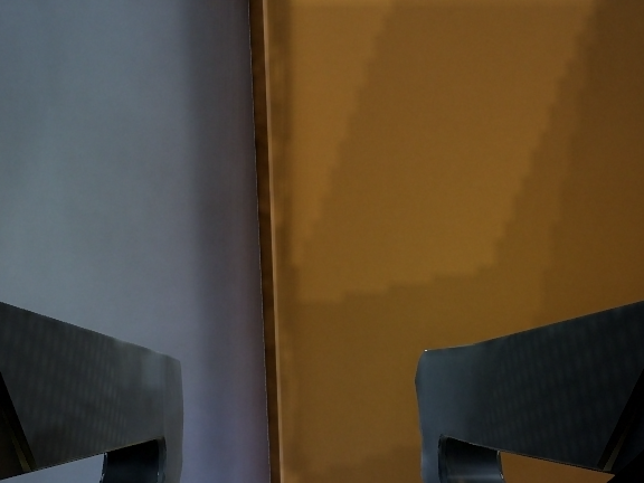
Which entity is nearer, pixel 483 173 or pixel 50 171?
pixel 50 171

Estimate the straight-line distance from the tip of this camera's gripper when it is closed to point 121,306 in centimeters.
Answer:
5.9

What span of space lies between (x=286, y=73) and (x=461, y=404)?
2.87 inches

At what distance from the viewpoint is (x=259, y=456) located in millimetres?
168

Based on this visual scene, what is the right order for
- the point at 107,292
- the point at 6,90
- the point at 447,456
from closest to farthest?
the point at 447,456, the point at 6,90, the point at 107,292

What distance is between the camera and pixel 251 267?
145mm

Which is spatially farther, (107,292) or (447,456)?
(107,292)

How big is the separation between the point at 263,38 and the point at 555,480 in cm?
14.9

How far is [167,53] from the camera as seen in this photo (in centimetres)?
12.1

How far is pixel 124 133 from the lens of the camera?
0.124 meters

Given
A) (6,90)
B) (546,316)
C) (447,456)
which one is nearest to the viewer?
(447,456)

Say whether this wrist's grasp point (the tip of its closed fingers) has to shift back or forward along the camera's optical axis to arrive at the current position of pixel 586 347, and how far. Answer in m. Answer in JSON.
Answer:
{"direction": "back", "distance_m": 0.049}

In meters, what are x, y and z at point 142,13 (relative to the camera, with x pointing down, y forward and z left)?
(-0.039, 0.117, 0.031)

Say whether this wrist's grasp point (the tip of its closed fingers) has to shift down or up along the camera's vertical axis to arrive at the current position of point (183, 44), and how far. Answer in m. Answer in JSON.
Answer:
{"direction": "up", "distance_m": 0.057}

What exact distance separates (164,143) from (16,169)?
2.7cm

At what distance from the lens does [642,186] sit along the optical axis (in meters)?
0.160

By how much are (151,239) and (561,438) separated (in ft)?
0.331

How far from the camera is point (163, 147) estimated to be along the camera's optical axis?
128mm

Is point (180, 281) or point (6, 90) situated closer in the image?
point (6, 90)

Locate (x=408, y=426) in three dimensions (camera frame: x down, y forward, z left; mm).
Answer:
(45, 167, -21)

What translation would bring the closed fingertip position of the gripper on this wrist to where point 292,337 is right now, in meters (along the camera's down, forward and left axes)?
(-0.001, 0.052, 0.003)

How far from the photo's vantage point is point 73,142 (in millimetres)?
122

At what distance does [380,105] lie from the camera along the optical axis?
0.131 metres

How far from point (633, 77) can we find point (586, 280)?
0.048m

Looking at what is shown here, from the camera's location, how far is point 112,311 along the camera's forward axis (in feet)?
0.453

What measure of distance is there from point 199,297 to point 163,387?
0.067 m

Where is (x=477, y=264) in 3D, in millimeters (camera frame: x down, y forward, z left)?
(5, 154, -34)
